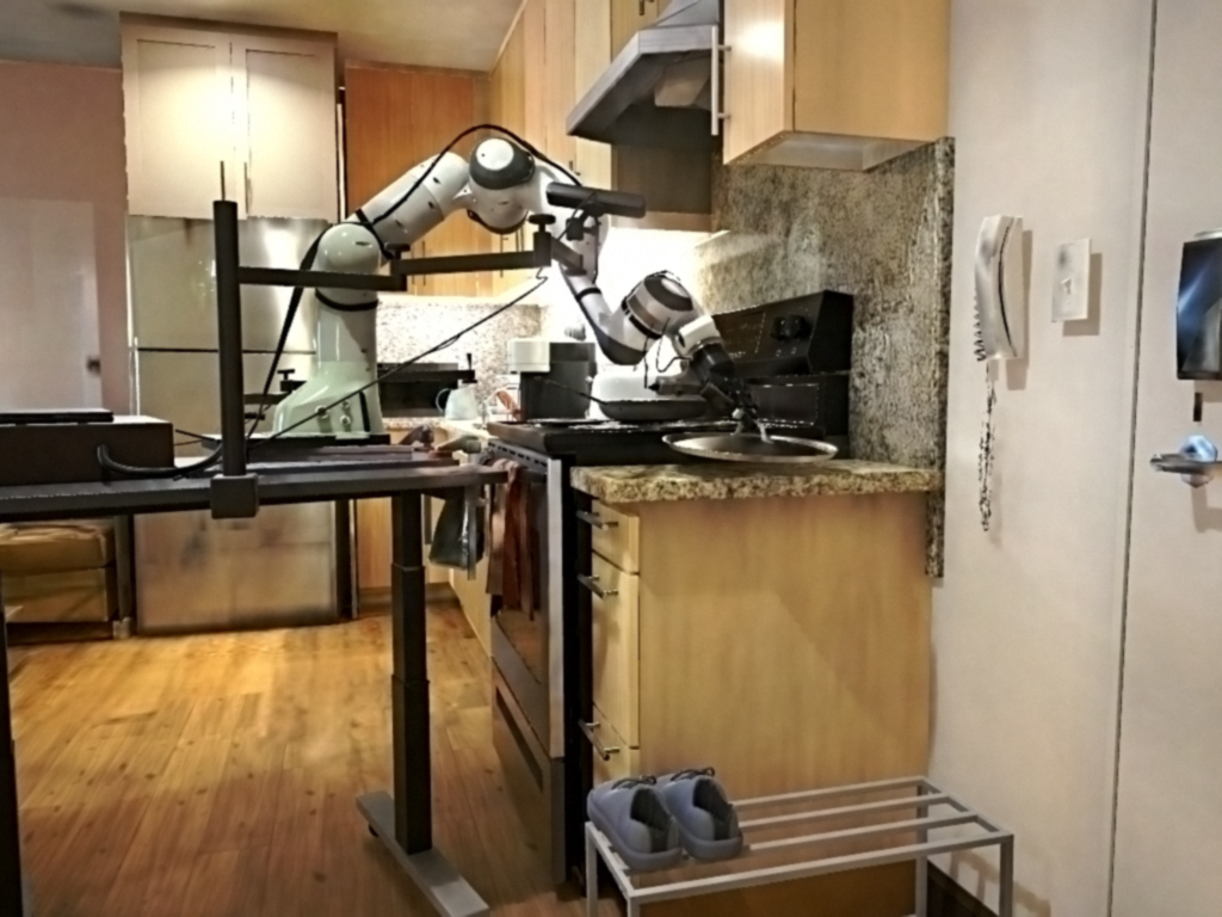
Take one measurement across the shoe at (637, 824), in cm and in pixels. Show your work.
Physical size ≈ 10.2 cm
Edges: (608, 839), (668, 810)
Apparent size = √((668 − 608)² + (839 − 810)²) = 67 px
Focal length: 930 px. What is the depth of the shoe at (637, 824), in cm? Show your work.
Distance = focal length × physical size / apparent size = 930 × 10.2 / 67 = 141.6 cm
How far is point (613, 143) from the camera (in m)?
2.512
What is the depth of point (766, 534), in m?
1.631
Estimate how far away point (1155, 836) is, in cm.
126.4
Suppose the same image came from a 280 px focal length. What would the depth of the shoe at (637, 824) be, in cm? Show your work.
Distance = focal length × physical size / apparent size = 280 × 10.2 / 67 = 42.6 cm
